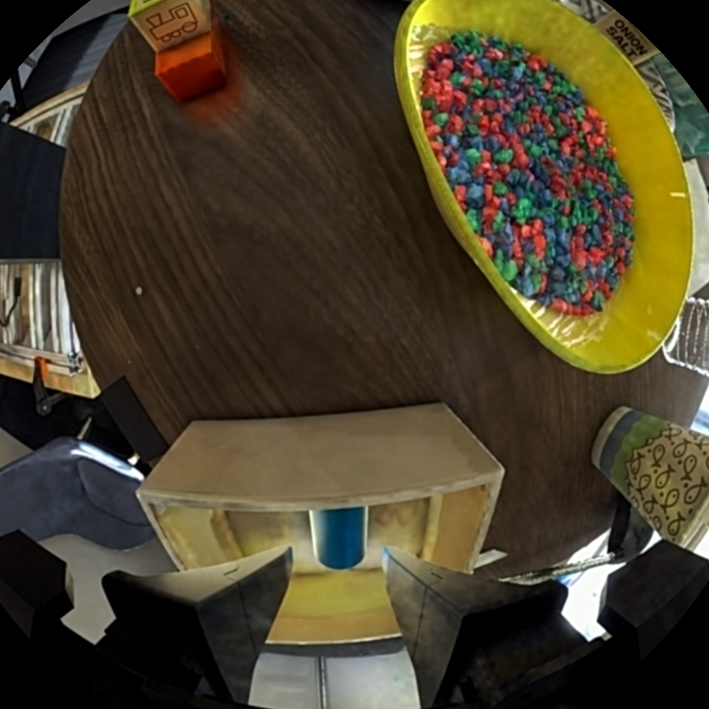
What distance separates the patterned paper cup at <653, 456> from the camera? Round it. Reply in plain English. The patterned paper cup at <653, 456> sits about 0.12 m away.
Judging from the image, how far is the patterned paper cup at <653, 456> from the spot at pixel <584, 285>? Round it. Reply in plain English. Around 0.14 m.
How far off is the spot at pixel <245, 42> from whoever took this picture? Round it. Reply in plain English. 0.09 m.
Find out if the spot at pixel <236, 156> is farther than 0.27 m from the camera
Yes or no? no
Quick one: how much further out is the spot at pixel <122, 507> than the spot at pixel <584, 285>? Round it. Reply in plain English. My estimate is 0.80 m.
